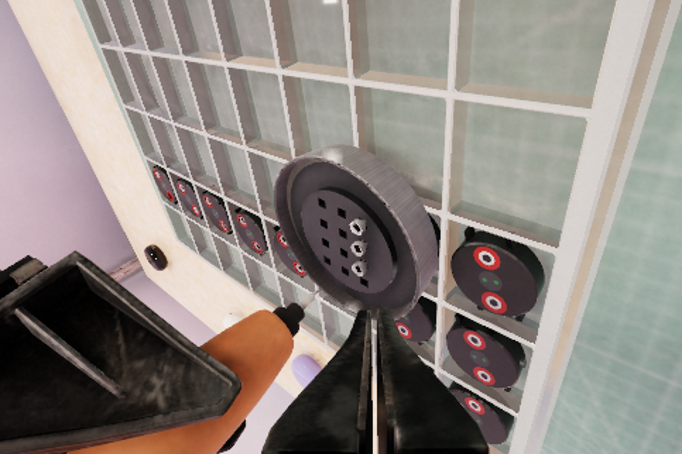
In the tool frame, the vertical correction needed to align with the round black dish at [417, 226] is 4.6 cm up.
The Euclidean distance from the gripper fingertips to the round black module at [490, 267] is 6.7 cm.
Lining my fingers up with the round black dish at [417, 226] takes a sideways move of 2.1 cm to the right.
